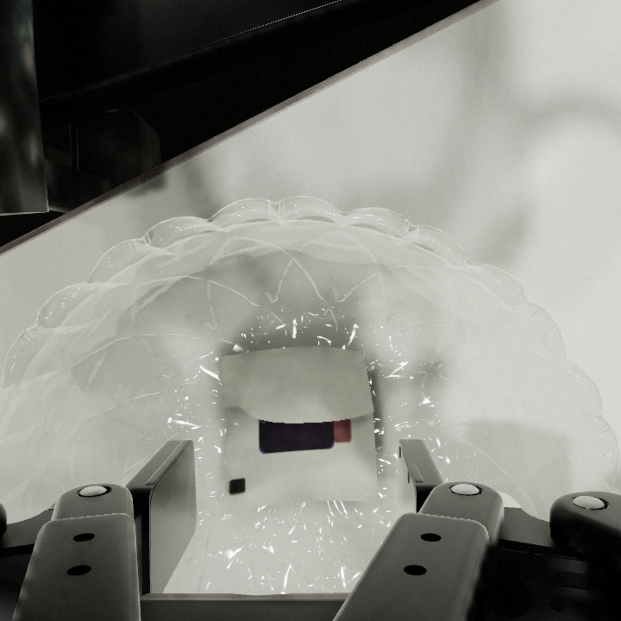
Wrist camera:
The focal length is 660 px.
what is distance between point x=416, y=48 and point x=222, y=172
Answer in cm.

Approx. 6.1 centimeters.

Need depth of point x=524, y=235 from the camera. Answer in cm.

Approx. 17.2 centimeters.

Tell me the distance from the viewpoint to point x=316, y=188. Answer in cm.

Approx. 17.4 centimeters.

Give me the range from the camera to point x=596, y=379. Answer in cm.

Approx. 17.4 centimeters.

